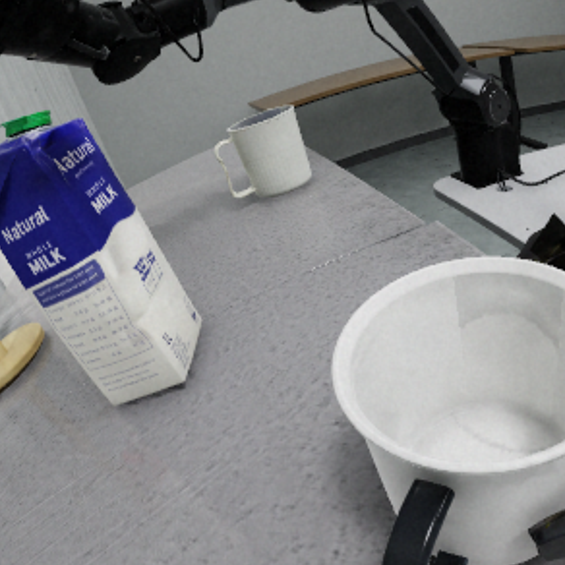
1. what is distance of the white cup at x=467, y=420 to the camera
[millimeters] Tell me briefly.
Around 196 millimeters.
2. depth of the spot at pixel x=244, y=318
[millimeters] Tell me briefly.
It's about 352 millimeters away.
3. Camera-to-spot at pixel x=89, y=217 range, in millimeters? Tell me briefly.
Depth: 257 millimeters.
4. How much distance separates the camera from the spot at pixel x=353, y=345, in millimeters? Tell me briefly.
Close to 150 millimeters.
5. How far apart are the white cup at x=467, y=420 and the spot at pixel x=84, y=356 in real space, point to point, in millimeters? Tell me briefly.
Straight line: 248 millimeters.
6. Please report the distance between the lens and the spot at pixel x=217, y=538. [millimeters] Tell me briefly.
Somewhere near 195 millimeters.
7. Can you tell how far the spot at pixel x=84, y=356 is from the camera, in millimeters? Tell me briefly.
I'd say 293 millimeters.
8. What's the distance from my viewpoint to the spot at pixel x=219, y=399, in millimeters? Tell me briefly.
Around 283 millimeters.
